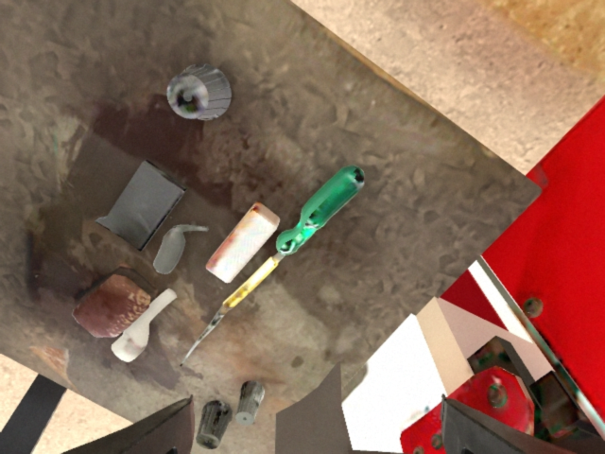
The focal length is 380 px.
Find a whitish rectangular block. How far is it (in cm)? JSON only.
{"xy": [229, 252], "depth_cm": 40.8}
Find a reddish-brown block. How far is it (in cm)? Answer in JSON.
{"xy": [104, 309], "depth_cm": 46.9}
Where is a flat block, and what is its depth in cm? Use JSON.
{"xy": [137, 198], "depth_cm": 41.2}
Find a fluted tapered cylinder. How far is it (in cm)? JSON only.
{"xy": [191, 98], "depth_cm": 33.8}
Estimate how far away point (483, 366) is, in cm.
34.6
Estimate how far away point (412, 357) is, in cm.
41.6
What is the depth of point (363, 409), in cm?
45.3
